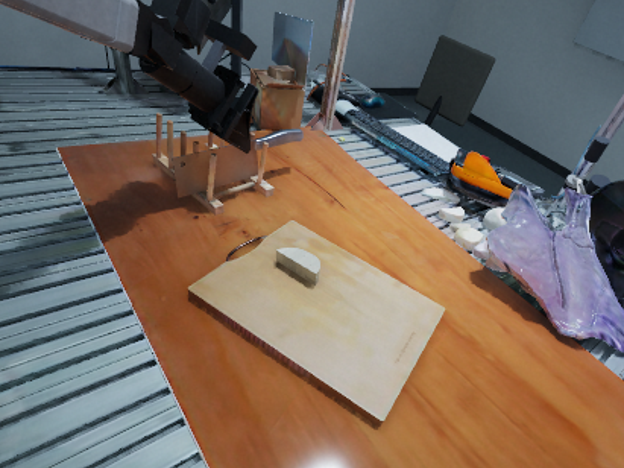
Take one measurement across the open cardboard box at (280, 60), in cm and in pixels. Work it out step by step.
Physical size ≈ 29.9 cm
Endpoints: (272, 129), (286, 13)
Apparent size = √((286 - 272)² + (129 - 13)²) = 117 px
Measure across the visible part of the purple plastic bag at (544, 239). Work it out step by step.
Physical size ≈ 29.1 cm
Endpoints: (526, 185), (579, 340)
Apparent size = √((579 - 526)² + (340 - 185)²) = 164 px
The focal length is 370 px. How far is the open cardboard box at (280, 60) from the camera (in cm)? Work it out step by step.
Distance from the camera = focal length × physical size / apparent size = 370 × 29.9 / 117 = 94.6 cm
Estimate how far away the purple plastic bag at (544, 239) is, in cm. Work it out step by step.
Distance from the camera = focal length × physical size / apparent size = 370 × 29.1 / 164 = 65.7 cm
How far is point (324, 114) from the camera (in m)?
1.056
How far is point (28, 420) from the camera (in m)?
0.385
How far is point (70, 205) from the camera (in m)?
0.634
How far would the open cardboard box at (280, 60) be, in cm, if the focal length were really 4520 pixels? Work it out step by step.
Distance from the camera = focal length × physical size / apparent size = 4520 × 29.9 / 117 = 1155.1 cm
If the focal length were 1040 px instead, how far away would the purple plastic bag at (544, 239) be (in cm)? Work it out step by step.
Distance from the camera = focal length × physical size / apparent size = 1040 × 29.1 / 164 = 184.5 cm
